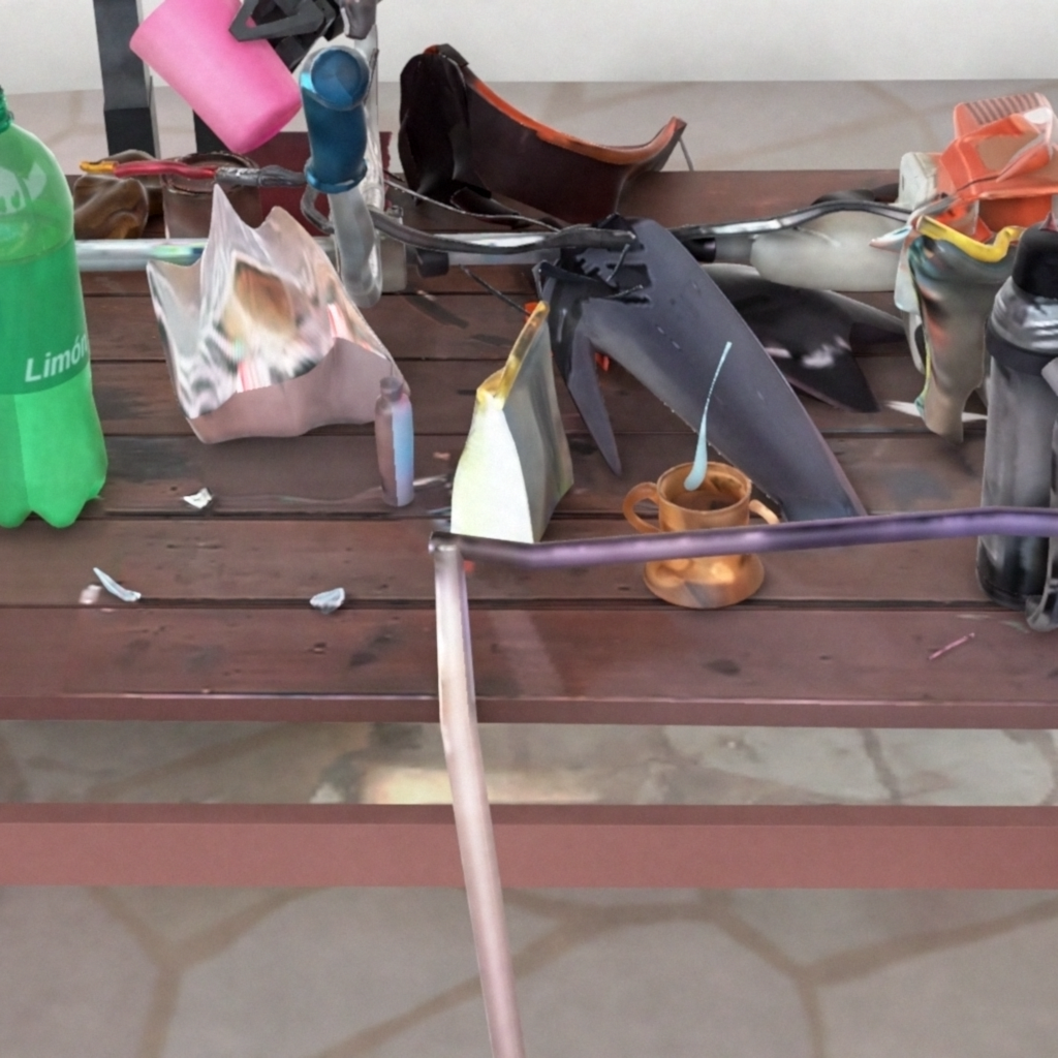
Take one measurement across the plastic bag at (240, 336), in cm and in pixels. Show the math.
Actual span ≈ 14.9 cm
Edges: (171, 381), (337, 275)
Span in the image = sqrt((337 - 171)^2 + (381 - 275)^2) = 197 px
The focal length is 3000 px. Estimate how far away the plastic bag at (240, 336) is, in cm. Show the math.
Distance from the camera = focal length * actual span / span in the image = 3000 * 14.9 / 197 = 226.9 cm
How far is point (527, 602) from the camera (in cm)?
211.6
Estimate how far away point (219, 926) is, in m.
2.99
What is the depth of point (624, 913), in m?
2.98
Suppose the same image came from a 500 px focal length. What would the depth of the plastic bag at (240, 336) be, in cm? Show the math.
Distance from the camera = focal length * actual span / span in the image = 500 * 14.9 / 197 = 37.8 cm
